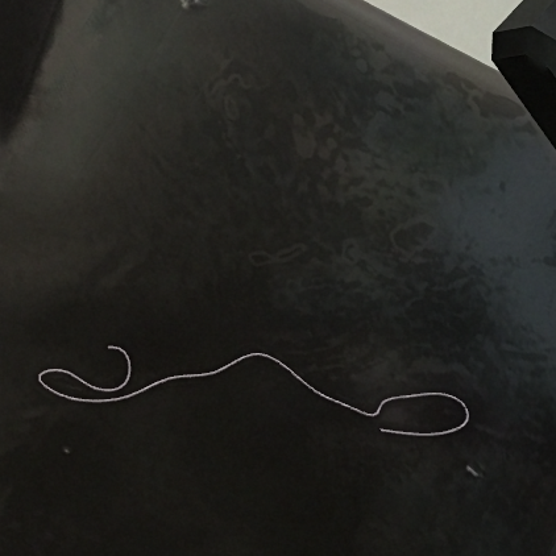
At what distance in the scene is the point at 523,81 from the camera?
57.2 centimetres

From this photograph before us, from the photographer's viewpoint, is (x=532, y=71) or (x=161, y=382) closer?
(x=532, y=71)

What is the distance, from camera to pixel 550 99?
1.868ft

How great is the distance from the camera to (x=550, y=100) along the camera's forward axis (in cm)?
57.0

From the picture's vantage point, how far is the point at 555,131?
0.58 m

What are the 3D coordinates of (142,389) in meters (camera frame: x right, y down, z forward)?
(-0.059, 0.049, 0.874)

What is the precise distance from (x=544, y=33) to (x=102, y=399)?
14.41 inches

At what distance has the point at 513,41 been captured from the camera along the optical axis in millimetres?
567

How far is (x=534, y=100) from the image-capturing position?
1.888ft

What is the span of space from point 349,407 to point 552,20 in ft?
1.19

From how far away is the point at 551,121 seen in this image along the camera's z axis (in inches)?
22.74

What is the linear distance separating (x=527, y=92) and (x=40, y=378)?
35.2cm

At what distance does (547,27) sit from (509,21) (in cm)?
1.7

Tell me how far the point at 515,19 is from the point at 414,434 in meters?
0.36

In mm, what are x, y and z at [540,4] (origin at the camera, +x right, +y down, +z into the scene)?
(75, -78, 568)

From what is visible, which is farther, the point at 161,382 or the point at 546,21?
the point at 161,382

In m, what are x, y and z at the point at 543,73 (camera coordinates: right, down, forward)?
(0.075, -0.058, 0.562)

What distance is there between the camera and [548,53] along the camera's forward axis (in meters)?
0.56

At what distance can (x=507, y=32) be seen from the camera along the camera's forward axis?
56.9cm

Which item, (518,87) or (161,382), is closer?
(518,87)
